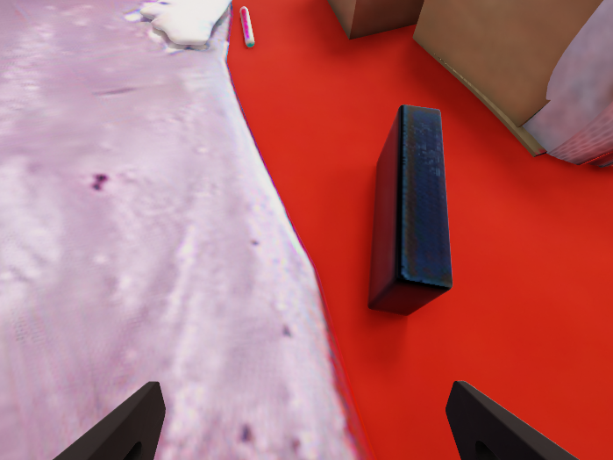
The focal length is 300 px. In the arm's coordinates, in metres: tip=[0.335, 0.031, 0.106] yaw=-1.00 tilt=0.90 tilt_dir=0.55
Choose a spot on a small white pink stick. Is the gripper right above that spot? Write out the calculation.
Small white pink stick: at (246, 32)
Going straight down, the gripper lands at: (293, 394)
Error right in the picture ~ -0.059 m
Error up in the picture ~ 0.418 m
Picture right, in the arm's axes = (cos(yaw), sin(yaw)) = (cos(-1.00), sin(-1.00)) = (0.540, -0.841)
Picture up, in the arm's axes = (-sin(yaw), cos(yaw)) = (0.841, 0.540)
Move = error right * picture right + error up * picture up = -0.059 * (0.540, -0.841) + 0.418 * (0.841, 0.540) = (0.320, 0.275) m
Goal = tip + move = (0.335, 0.031) + (0.320, 0.275) = (0.655, 0.306) m
Length of the move = sqrt(0.320**2 + 0.275**2) = 0.422 m
Lined up (within 0.02 m)? 0.422 >= 0.02, so no
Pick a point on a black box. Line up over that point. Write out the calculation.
Black box: at (409, 143)
Going straight down, the gripper lands at: (293, 394)
Error right in the picture ~ 0.085 m
Error up in the picture ~ 0.165 m
Picture right, in the arm's axes = (cos(yaw), sin(yaw)) = (cos(-1.00), sin(-1.00)) = (0.540, -0.841)
Picture up, in the arm's axes = (-sin(yaw), cos(yaw)) = (0.841, 0.540)
Move = error right * picture right + error up * picture up = 0.085 * (0.540, -0.841) + 0.165 * (0.841, 0.540) = (0.185, 0.018) m
Goal = tip + move = (0.335, 0.031) + (0.185, 0.018) = (0.520, 0.049) m
Length of the move = sqrt(0.185**2 + 0.018**2) = 0.186 m
Lined up before the move (within 0.02 m)? 0.186 >= 0.02, so no
